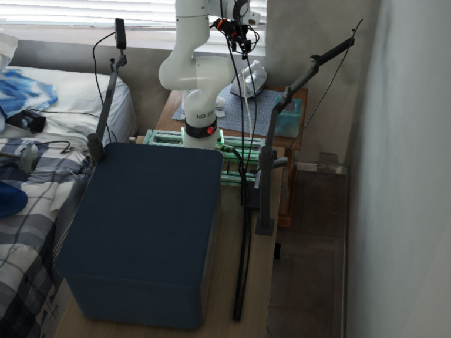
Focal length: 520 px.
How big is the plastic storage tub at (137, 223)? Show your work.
Real span ≈ 54.9 cm
Edges: (128, 322), (148, 144)
Apparent span = √((148 - 128)² + (322 - 144)²) = 179 px
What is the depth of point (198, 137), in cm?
186.9
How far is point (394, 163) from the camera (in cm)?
140.1
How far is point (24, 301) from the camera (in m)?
1.771
